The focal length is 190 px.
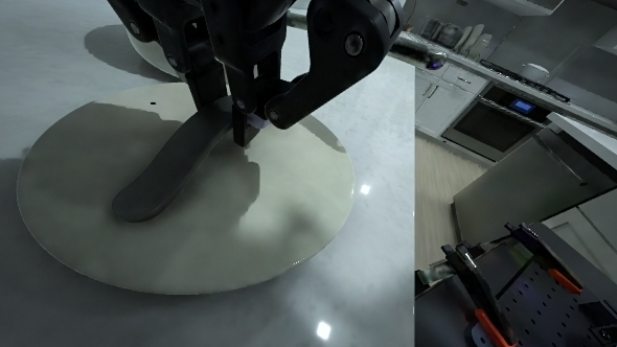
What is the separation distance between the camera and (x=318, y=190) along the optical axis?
0.138 metres

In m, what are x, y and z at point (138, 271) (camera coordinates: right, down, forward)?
(-0.070, 0.040, 0.079)

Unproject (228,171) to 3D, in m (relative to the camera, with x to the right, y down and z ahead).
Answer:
(-0.052, -0.001, 0.127)

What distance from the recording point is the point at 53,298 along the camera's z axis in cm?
9.0

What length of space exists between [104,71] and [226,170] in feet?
0.734

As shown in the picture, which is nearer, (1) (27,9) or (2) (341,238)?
(2) (341,238)

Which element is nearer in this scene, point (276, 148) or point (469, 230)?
point (276, 148)

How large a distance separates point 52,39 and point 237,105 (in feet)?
1.056

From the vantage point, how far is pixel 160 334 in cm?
9.2

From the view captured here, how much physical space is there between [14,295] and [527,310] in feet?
1.570

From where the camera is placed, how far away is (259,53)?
8.0 centimetres

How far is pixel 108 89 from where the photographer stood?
0.657 feet

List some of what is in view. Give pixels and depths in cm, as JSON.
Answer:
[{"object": "cream lid", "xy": [114, 179], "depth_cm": 10.3}]

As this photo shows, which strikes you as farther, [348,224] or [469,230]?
[469,230]

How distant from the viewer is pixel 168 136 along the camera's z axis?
135 mm

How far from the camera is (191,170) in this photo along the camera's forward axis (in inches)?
4.06

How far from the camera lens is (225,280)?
0.085 meters

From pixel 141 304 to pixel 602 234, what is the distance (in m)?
1.471
